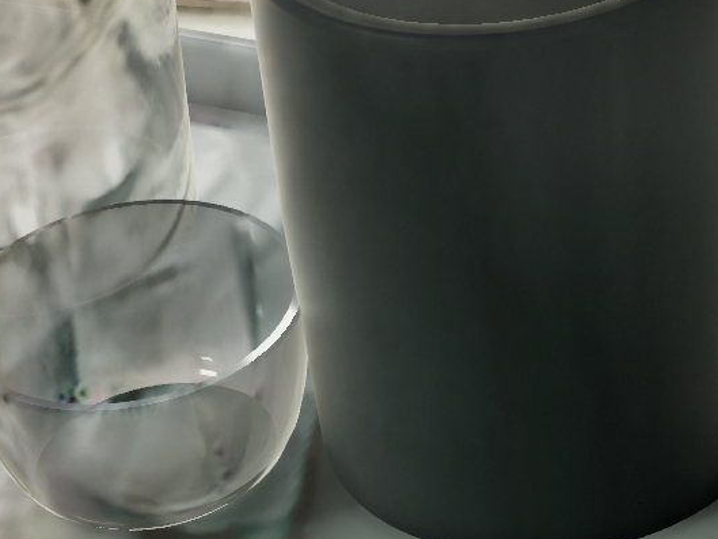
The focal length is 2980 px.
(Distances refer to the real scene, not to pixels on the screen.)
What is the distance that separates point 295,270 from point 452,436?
0.139 feet

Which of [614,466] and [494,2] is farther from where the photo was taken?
[614,466]

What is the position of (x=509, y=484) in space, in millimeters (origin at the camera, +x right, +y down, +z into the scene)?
(26, 37, 520)

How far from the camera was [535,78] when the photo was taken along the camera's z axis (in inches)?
18.66

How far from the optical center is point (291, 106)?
1.643ft

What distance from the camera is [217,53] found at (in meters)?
0.665

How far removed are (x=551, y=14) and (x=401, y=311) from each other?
61 mm

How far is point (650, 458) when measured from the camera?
0.521m

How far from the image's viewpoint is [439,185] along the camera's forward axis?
487 millimetres

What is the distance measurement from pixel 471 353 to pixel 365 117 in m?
0.047

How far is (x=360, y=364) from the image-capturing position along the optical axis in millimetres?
522

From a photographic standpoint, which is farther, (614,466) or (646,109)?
(614,466)

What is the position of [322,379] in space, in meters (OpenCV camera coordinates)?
(-0.007, 0.020, 0.539)

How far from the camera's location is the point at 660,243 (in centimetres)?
49.9

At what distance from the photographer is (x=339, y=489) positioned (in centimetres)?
55.0

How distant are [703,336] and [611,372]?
0.019 metres
